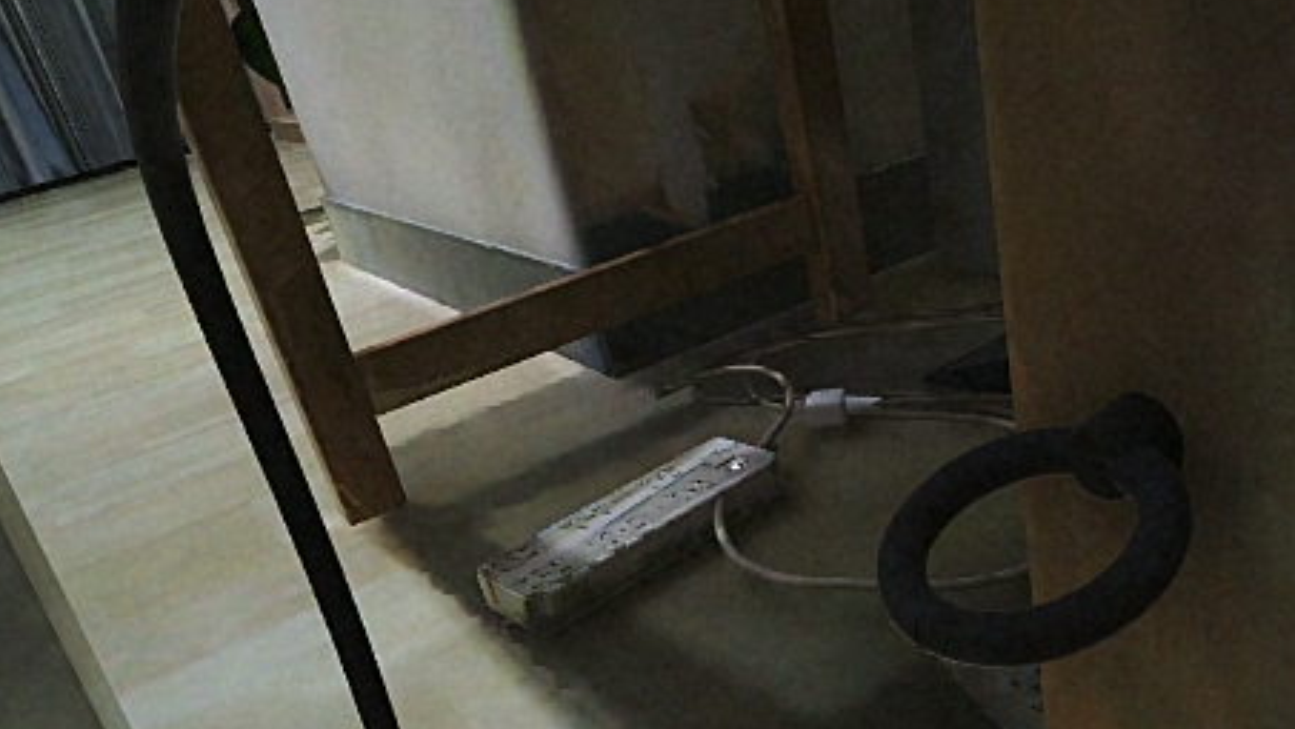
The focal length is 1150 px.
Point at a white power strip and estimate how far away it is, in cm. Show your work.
Pixel: (544, 564)
Opposite edges: (495, 610), (777, 456)
Size in pixels = sqrt((777 - 495)^2 + (610 - 456)^2) = 321 px
Actual size ≈ 21.1 cm
Depth = focal length * actual size / size in pixels = 1150 * 21.1 / 321 = 75.6 cm
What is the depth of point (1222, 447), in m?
0.153
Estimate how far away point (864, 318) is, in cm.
105.1
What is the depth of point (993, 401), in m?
0.831
